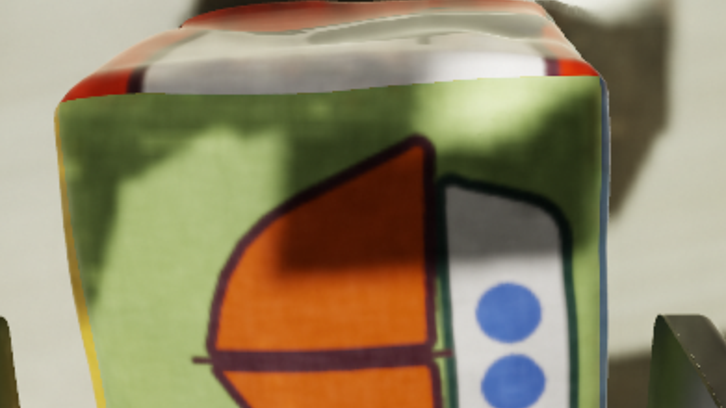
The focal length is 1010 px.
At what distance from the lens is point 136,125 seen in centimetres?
13.6

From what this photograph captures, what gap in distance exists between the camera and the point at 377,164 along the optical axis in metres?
0.135

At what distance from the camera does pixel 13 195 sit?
0.223 meters

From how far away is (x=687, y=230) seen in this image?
21.8cm

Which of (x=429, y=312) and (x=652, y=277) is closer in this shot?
(x=429, y=312)

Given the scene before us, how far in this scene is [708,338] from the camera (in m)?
0.121

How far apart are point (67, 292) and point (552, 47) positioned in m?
0.134

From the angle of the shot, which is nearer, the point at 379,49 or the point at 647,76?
the point at 379,49

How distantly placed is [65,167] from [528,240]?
64 mm

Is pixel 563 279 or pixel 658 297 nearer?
pixel 563 279

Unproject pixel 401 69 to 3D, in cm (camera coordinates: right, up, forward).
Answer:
(0.5, 1.8, 13.5)

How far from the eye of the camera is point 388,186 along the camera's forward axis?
0.136 metres

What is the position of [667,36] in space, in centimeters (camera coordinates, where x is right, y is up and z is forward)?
(6.2, 3.4, 20.6)

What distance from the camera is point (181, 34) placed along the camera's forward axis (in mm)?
170

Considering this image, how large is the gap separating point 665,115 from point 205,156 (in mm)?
113

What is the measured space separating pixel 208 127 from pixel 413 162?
0.027 metres

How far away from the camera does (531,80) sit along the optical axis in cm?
13.2

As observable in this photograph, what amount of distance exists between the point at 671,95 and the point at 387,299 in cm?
9.9

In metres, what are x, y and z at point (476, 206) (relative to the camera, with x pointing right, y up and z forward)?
(0.015, 0.000, 0.136)

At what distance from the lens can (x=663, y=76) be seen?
8.21 inches
